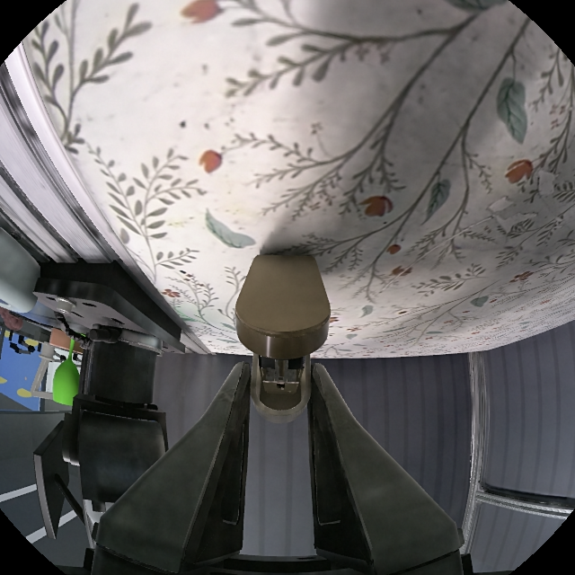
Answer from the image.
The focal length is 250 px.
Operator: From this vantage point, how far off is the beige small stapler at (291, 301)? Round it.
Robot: 0.07 m
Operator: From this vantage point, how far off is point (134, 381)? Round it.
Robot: 0.16 m
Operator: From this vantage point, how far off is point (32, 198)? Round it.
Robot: 0.06 m
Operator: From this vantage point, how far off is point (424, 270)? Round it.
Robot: 0.12 m
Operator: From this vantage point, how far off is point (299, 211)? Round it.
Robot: 0.09 m
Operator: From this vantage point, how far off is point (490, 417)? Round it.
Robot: 0.48 m
